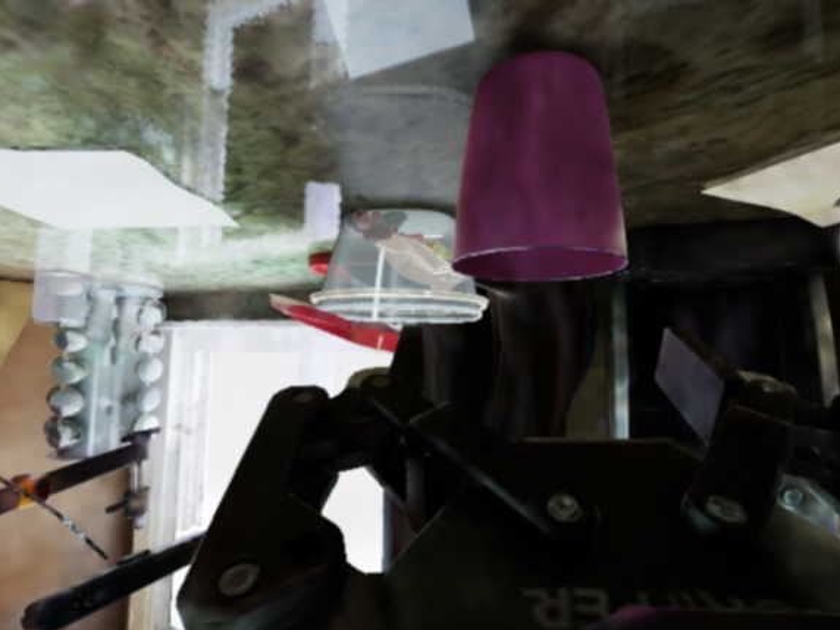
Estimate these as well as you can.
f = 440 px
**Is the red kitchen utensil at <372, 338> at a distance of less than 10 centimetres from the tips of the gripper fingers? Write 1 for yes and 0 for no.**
0

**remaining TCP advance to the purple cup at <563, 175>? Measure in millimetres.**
17 millimetres

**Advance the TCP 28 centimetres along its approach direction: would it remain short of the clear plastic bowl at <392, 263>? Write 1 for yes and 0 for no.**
0

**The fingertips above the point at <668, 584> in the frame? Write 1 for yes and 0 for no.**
1

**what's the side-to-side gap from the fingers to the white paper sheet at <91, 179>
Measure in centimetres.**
Left by 29.7 centimetres

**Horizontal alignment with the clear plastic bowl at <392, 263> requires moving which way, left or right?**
Left

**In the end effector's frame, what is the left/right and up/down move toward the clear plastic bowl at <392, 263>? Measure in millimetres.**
Left by 81 millimetres / down by 27 millimetres

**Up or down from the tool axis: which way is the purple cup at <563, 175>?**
Up

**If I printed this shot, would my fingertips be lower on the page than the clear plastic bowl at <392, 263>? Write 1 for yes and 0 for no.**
1

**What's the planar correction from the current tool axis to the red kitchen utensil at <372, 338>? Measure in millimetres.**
Left by 92 millimetres / down by 71 millimetres

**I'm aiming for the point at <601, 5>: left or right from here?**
Right

